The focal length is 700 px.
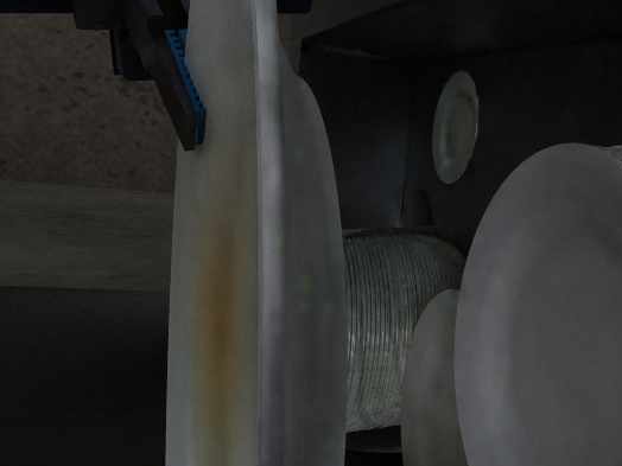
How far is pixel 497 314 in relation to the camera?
476 mm

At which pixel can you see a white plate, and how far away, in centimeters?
(573,312), 39.3 centimeters

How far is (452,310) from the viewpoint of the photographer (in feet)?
2.119

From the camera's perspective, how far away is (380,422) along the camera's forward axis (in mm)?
809

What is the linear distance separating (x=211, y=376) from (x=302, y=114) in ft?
0.541

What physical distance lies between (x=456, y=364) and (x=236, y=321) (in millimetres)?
298

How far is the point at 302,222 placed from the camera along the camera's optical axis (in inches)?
4.77

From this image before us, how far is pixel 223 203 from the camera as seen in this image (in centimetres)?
27.0

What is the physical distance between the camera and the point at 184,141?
0.264 meters

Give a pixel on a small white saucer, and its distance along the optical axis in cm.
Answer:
(451, 115), 92.9 cm

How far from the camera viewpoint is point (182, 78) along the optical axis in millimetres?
265

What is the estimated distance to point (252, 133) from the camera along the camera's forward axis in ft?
0.746

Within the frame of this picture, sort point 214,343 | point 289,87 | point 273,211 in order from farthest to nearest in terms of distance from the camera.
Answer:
1. point 214,343
2. point 289,87
3. point 273,211

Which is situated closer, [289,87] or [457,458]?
[289,87]

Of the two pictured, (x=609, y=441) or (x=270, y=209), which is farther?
(x=609, y=441)

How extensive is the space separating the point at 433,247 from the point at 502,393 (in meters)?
0.369

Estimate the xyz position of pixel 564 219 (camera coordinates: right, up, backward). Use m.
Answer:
(0.152, 0.008, -0.405)

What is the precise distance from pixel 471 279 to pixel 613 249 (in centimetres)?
14.6

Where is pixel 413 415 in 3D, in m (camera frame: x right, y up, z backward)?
(0.109, -0.195, -0.728)
